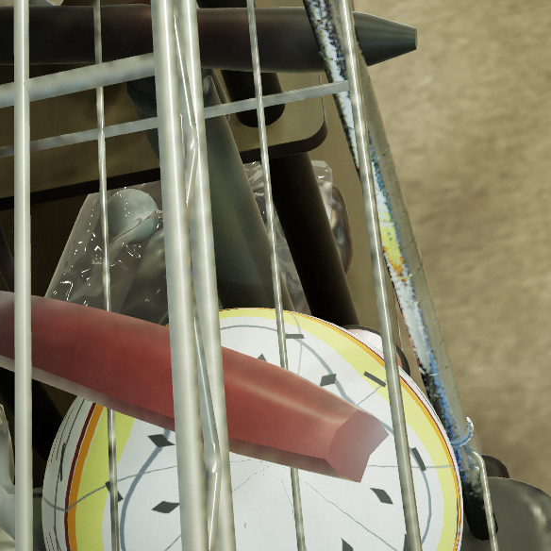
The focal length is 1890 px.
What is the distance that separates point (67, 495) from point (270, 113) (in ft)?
0.82

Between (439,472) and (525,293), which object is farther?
(525,293)

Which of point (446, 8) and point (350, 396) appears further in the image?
point (446, 8)

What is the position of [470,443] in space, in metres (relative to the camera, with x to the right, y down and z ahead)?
(0.114, 0.098, 1.102)

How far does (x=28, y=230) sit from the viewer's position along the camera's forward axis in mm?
303

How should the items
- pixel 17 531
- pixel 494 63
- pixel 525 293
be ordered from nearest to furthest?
pixel 17 531 → pixel 525 293 → pixel 494 63

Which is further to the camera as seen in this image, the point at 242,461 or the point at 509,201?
the point at 509,201

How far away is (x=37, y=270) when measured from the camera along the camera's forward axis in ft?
4.85

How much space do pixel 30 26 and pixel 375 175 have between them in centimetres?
17.3

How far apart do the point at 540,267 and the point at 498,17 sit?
25.0 centimetres

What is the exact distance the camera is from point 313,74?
1.07 metres

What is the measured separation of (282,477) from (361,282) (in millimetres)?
529

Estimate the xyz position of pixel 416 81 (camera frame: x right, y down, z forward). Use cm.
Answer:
(11.6, -16.0, 155.5)

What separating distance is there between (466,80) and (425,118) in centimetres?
4.8

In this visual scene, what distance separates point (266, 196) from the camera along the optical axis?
66.9 cm

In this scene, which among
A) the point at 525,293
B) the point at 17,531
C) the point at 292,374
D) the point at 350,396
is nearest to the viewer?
the point at 17,531

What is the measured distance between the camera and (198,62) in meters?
0.33

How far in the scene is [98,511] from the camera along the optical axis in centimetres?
91.7

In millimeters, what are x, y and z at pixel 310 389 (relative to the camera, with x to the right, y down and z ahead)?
(10, 33, 543)

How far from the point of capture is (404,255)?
92.9 cm

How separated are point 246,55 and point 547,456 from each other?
0.59m

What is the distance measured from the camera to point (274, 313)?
0.98m

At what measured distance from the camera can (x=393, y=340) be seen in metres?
0.65
